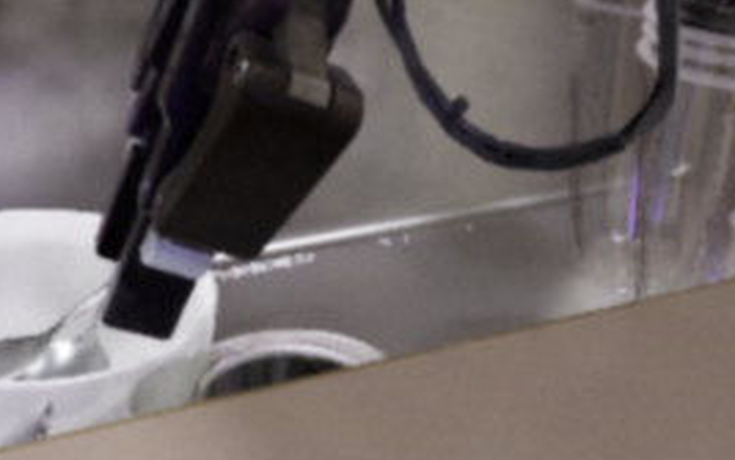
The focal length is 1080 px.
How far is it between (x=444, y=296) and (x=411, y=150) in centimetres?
10.0

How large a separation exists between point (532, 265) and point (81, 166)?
0.886 feet

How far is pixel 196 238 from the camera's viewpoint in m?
0.26

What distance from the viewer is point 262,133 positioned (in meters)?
0.23

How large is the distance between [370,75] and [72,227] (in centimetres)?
20.1

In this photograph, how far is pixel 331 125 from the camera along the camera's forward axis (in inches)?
9.11

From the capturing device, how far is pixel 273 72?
0.23 m

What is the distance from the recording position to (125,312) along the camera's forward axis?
0.29 metres

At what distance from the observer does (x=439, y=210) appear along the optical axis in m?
0.69

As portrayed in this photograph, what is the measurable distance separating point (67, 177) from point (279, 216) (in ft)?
1.14

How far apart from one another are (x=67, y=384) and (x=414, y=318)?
0.806 feet

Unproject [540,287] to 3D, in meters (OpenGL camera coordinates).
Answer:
(0.099, -0.034, -0.634)

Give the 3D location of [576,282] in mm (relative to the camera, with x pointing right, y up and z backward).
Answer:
(120, -31, -640)

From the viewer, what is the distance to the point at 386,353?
1.865ft

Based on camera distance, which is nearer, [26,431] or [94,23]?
[26,431]

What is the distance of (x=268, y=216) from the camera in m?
0.25

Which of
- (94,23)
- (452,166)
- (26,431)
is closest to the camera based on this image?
(26,431)

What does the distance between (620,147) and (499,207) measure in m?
0.27

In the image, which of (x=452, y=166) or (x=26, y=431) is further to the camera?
(x=452, y=166)

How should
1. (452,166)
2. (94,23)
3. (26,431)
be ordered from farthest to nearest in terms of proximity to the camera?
(452,166) → (94,23) → (26,431)

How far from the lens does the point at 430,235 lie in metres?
0.68

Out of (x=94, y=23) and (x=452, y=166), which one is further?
(x=452, y=166)

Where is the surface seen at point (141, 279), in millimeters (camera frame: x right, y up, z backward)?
(-61, -13, -291)
